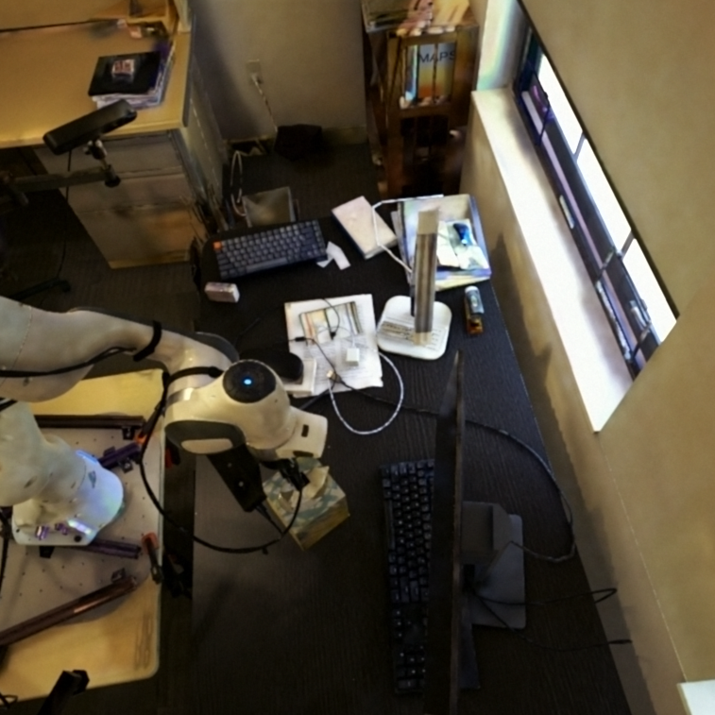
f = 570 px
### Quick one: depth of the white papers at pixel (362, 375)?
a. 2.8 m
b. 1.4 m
b

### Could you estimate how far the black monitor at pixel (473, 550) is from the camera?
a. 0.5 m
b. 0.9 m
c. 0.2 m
b

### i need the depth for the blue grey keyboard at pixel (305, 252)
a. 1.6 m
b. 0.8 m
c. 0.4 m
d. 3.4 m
a

